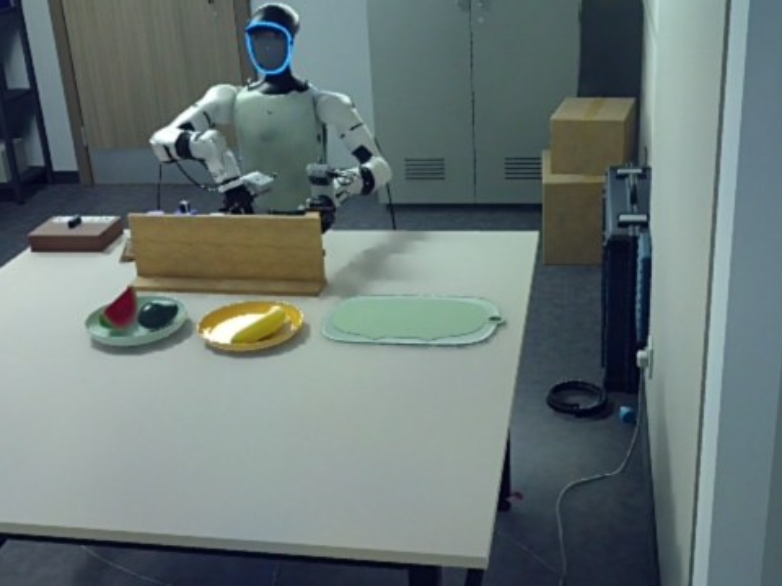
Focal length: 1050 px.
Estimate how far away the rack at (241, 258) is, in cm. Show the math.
Physical size ~ 42.0 cm
Opposite edges: (133, 251), (324, 257)
Apparent size = sqrt((324 - 133)**2 + (257 - 251)**2) = 191 px
Distance from the camera = focal length * physical size / apparent size = 1050 * 42.0 / 191 = 230.9 cm
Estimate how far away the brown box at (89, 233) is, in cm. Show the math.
Physical size ~ 21.8 cm
Opposite edges: (29, 233), (123, 233)
Apparent size = 123 - 29 = 94 px
Distance from the camera = focal length * physical size / apparent size = 1050 * 21.8 / 94 = 243.5 cm
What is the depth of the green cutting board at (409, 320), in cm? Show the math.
Physical size ~ 34.6 cm
Opposite edges: (322, 320), (506, 320)
Apparent size = 506 - 322 = 184 px
Distance from the camera = focal length * physical size / apparent size = 1050 * 34.6 / 184 = 197.4 cm
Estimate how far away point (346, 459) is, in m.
1.543
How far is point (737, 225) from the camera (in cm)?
106.7
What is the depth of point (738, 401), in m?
1.143
